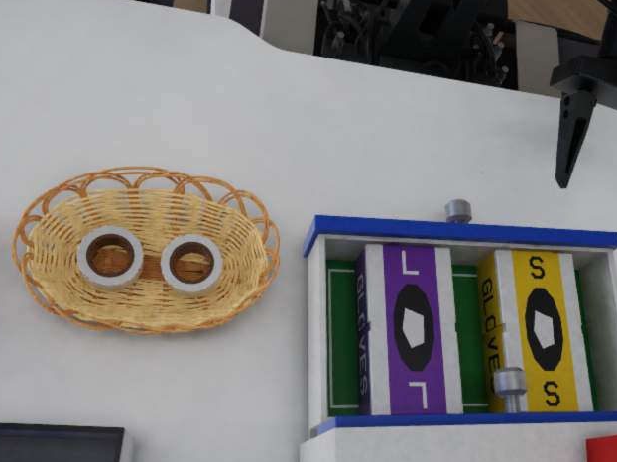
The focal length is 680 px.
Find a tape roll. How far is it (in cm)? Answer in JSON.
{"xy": [97, 236], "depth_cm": 48.1}
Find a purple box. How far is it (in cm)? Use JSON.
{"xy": [409, 284], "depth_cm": 51.0}
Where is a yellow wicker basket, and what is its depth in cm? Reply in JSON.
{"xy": [115, 312], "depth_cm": 48.3}
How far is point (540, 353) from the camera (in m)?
0.517
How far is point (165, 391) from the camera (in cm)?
50.0
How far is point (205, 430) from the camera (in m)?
0.498
